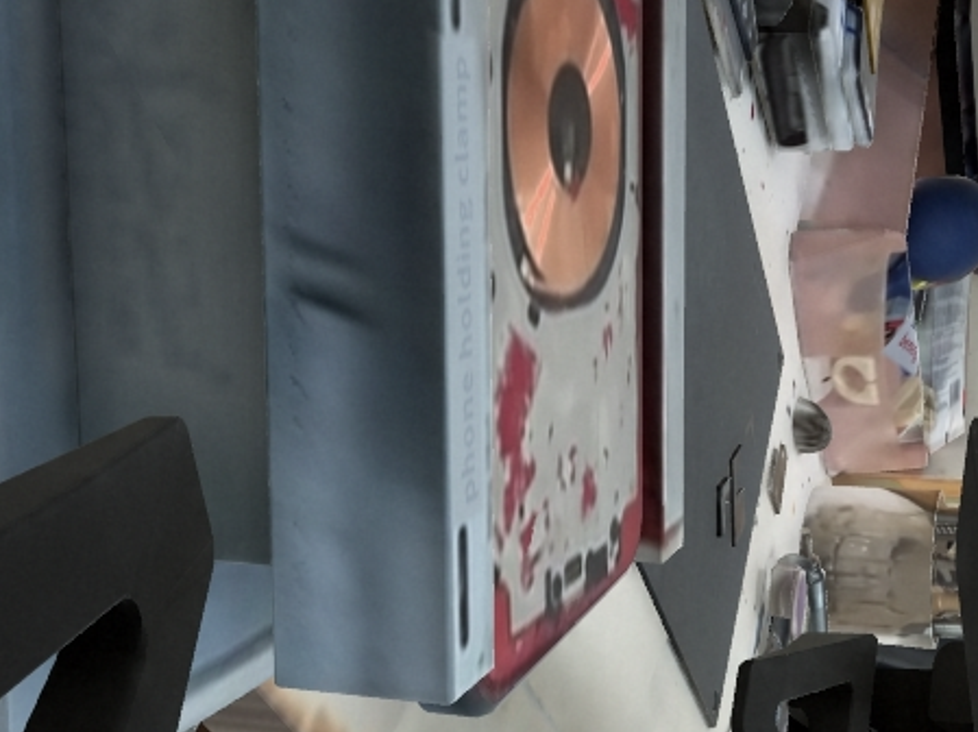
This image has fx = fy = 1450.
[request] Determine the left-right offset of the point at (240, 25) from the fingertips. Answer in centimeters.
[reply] Left by 5.0 centimeters.
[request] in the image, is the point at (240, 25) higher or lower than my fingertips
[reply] Higher.
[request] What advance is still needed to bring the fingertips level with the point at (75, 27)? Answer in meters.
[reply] 0.097 meters.
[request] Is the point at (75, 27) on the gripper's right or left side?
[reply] Left.
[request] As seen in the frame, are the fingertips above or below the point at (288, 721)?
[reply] Above.
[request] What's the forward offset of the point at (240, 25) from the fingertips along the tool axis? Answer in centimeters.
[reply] 9.1 centimeters.
